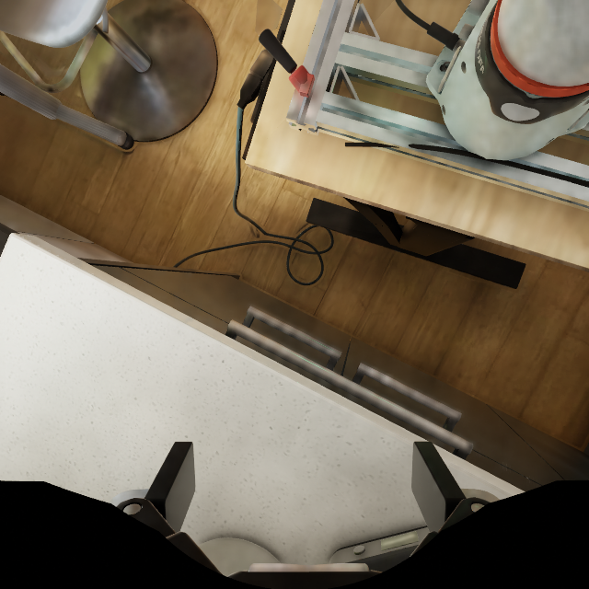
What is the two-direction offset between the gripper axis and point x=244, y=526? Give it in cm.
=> 6.1 cm left and 25.0 cm down.
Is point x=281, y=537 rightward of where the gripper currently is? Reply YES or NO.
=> NO.
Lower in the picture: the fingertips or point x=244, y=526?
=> Point x=244, y=526 is lower in the picture.
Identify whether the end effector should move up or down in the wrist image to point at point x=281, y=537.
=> Shift down, then it points at point x=281, y=537.
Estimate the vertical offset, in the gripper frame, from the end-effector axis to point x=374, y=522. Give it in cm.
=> A correction of 23.0 cm down.
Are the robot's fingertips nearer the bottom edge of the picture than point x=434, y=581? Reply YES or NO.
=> NO.
